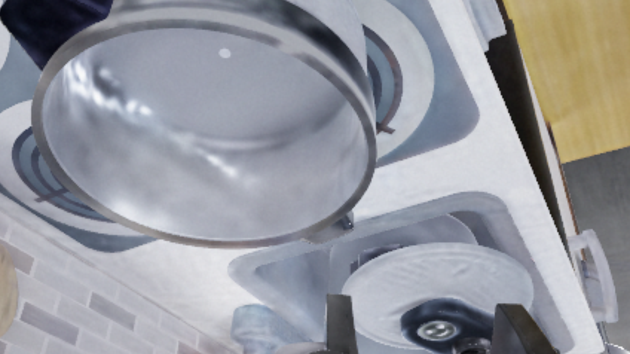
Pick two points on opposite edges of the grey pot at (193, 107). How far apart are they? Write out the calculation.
True size ≈ 12.3 cm
Edges: (36, 144), (365, 47)
Size in pixels = √((365 − 36)² + (144 − 47)²) = 343 px
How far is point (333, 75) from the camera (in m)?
0.189
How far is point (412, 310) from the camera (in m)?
0.401
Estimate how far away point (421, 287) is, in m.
0.387
